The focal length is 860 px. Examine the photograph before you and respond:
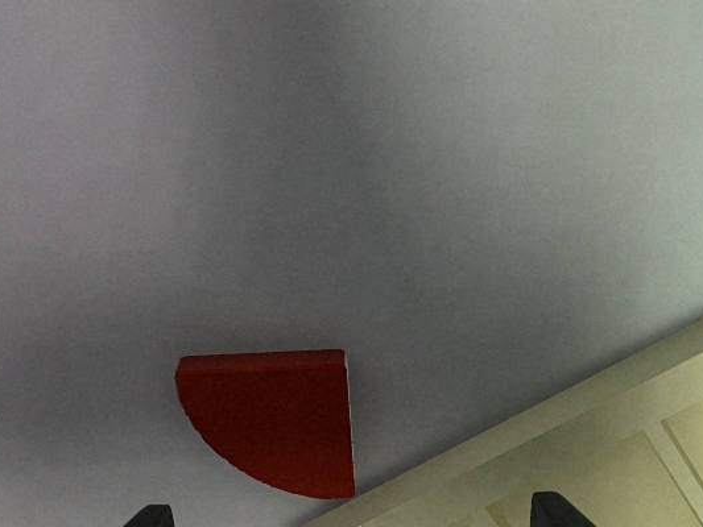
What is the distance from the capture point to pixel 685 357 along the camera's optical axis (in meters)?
0.12

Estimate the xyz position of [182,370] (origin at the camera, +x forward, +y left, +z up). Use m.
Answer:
(0.124, 0.025, -0.016)

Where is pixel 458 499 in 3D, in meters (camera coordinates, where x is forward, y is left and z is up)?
(0.131, -0.016, -0.036)

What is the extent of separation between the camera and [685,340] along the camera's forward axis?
0.12 meters

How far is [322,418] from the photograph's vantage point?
0.13m

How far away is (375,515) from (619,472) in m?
0.04

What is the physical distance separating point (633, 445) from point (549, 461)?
0.54 inches

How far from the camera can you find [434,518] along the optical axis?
0.13m

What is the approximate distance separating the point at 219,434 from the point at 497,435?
0.139ft

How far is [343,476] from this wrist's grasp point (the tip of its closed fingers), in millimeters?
27

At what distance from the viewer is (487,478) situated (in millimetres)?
129

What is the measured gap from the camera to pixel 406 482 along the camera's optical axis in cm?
13.5

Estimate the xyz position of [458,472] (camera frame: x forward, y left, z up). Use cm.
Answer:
(13.0, -1.6, -3.2)

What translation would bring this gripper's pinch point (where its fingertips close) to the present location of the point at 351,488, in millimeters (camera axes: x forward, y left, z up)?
(28, 0, -1)

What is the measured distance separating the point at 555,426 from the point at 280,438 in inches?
1.61

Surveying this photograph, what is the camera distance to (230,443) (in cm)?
12.9

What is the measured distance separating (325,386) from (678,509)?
0.199 feet

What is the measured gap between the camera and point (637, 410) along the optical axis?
124 millimetres

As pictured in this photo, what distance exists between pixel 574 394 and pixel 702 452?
2.2 cm

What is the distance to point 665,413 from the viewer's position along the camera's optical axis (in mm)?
124

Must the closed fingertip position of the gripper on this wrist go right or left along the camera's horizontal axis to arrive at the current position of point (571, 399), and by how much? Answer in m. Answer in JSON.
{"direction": "right", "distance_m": 0.033}
